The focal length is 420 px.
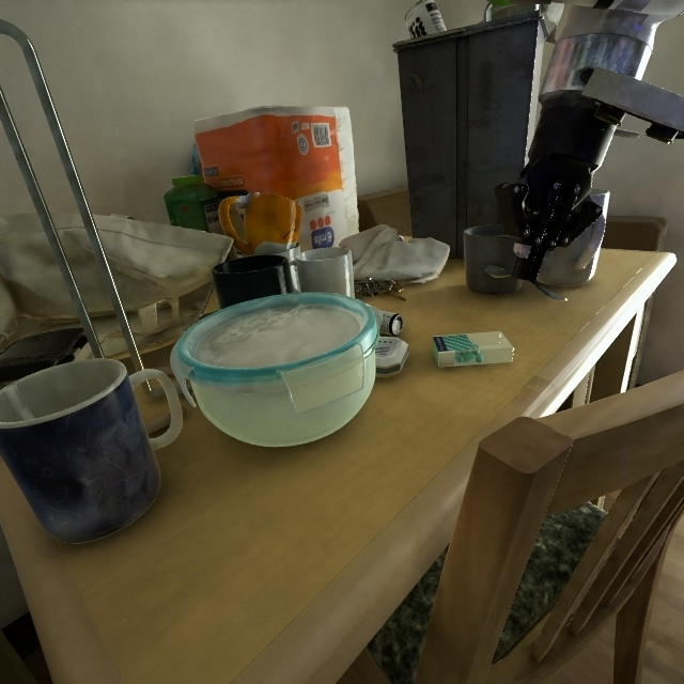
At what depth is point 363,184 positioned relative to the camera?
1411mm

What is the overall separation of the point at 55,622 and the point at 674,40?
66.75 inches

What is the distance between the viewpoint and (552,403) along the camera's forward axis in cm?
35.8

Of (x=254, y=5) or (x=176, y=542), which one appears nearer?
(x=176, y=542)

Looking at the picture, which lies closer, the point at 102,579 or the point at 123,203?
the point at 102,579

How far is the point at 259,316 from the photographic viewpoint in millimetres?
387

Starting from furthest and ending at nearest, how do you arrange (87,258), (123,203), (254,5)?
(254,5) → (123,203) → (87,258)

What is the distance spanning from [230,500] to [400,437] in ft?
0.432

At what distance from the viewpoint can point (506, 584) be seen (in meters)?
0.202

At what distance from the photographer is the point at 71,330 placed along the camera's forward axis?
1.741ft

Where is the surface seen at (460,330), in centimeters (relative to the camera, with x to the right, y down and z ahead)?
(14.0, -1.3, 49.3)

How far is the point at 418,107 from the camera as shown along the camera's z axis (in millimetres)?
700

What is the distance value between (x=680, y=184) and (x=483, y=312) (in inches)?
45.36

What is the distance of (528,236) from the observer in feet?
1.502

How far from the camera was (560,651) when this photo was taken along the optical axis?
1.207ft

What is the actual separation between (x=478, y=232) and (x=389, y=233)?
0.516 ft

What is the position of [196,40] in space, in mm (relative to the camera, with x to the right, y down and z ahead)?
(-327, -678, 937)
